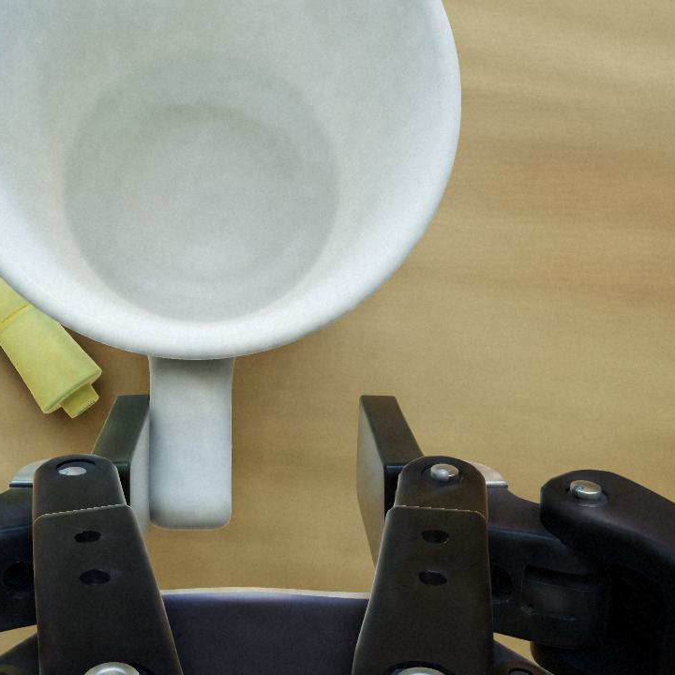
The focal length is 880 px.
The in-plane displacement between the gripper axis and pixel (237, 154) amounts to 0 centimeters to the left and 5 centimeters up.
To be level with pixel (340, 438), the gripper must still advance 6 centimeters.
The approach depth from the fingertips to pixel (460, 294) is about 8 centimeters.
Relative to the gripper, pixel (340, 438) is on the right.
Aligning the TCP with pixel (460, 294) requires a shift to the right.
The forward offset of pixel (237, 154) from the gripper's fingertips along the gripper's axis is 8 centimeters.
